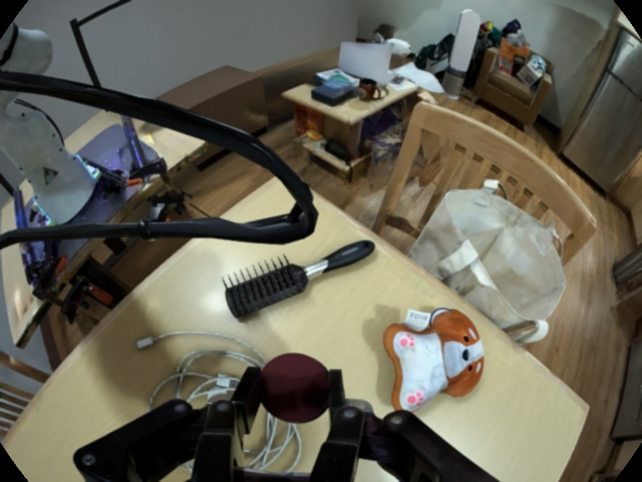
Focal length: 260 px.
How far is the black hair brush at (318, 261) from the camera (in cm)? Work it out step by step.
Physical size ≈ 21.9 cm
Opposite edges: (225, 299), (371, 241)
Apparent size = sqrt((371 - 225)^2 + (299 - 241)^2) = 157 px
Depth = focal length * physical size / apparent size = 260 * 21.9 / 157 = 36.3 cm
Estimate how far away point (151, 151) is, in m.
0.518
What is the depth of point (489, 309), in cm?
33.3
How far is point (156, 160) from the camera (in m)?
0.448
